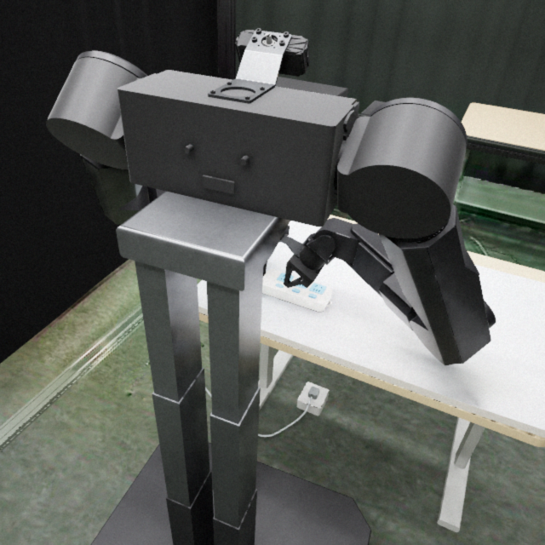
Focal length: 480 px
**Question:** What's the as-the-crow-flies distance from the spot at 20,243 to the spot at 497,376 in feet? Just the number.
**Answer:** 4.6

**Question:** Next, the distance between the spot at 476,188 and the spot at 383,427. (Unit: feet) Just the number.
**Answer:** 4.7

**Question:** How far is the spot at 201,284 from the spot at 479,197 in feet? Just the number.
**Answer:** 6.2

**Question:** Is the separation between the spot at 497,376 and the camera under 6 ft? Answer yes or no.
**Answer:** Yes.

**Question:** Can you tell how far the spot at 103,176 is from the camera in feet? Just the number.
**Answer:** 2.4

